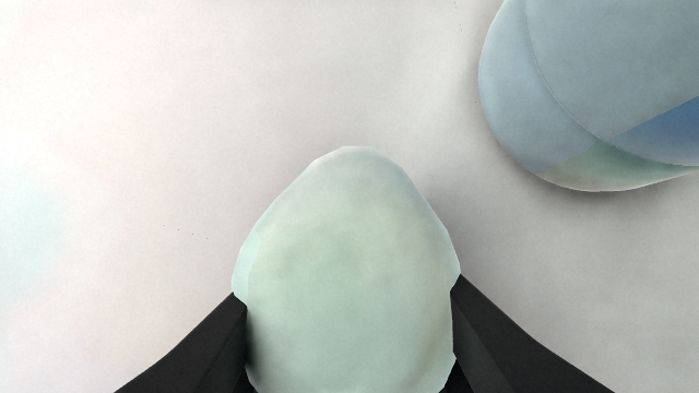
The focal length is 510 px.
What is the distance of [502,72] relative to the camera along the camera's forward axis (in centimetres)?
12.9

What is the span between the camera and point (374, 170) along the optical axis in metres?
0.098

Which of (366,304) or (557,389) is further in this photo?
(366,304)

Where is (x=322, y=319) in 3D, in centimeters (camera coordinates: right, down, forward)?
(-0.4, 1.9, 7.7)

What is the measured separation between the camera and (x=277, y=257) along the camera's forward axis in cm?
8.7

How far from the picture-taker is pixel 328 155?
10.8 centimetres

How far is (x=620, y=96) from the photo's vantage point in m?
0.093

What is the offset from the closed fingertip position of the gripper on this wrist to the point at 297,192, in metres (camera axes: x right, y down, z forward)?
(-0.010, -0.021, -0.005)

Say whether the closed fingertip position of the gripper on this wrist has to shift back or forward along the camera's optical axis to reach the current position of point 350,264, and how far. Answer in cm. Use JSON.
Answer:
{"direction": "back", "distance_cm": 2.3}

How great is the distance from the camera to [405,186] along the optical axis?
98 millimetres

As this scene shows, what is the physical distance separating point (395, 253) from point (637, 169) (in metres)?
0.069

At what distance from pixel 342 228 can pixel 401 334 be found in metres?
0.022

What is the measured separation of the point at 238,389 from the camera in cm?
9.1

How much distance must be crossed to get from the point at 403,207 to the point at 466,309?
2.3 centimetres

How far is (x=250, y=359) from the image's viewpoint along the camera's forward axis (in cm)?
8.1

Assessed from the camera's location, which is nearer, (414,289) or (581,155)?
(414,289)

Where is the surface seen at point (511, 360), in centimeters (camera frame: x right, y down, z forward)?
(2.0, 2.0, 6.2)

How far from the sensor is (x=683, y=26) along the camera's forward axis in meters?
0.072

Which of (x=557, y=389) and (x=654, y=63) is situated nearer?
(x=557, y=389)

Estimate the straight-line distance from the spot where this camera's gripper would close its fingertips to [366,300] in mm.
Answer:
27

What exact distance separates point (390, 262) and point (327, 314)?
1.3 centimetres

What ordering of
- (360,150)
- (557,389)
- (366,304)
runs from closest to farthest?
1. (557,389)
2. (366,304)
3. (360,150)

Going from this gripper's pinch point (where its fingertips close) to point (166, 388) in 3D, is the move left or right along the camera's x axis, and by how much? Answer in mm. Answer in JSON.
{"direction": "left", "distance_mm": 22}

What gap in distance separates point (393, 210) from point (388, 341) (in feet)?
0.086

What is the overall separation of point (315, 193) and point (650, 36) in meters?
0.061

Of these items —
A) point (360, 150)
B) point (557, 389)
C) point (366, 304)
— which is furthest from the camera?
point (360, 150)

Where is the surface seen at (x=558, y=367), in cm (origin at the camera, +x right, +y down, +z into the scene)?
(2.5, 2.0, 6.1)
